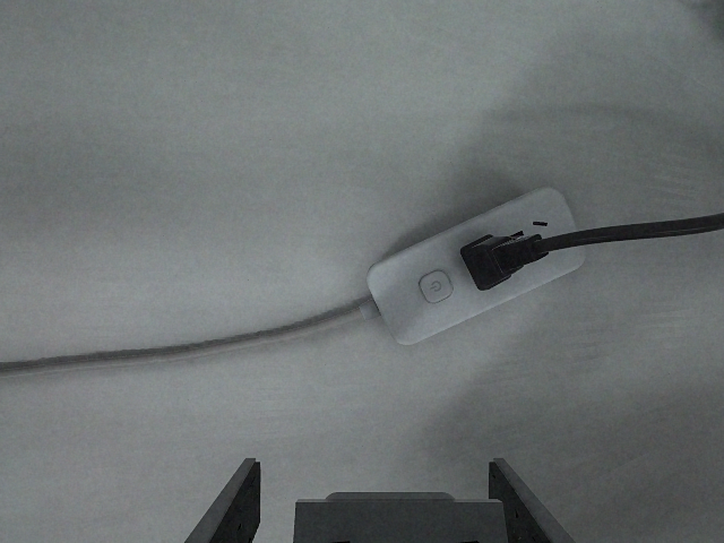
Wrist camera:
Query: Is the power strip cord near (77, 364) less than 400 mm out from the lens?
(A) No (B) Yes
Result: B
Query: what depth is the spot at pixel (269, 414) at
(A) 80 mm (B) 362 mm (C) 219 mm (D) 132 mm
Result: C
Query: Tell me the distance from the camera to the black power cord near (700, 226).
(A) 54 mm (B) 118 mm (C) 257 mm (D) 25 mm
Result: B
Query: camera to the black power plug near (497, 252) distance pls
(A) 103 mm (B) 249 mm (C) 160 mm
Result: C
Query: What's the depth of the spot at pixel (532, 494) in this frame?
(A) 112 mm (B) 218 mm
Result: A
Query: Estimate the camera's range to the spot at pixel (197, 188).
(A) 212 mm (B) 389 mm
Result: A
Query: what depth is the spot at pixel (329, 6) at
(A) 96 mm (B) 458 mm (C) 209 mm (D) 44 mm
Result: C
Query: please estimate depth for the spot at pixel (668, 244)
(A) 105 mm (B) 219 mm
Result: B
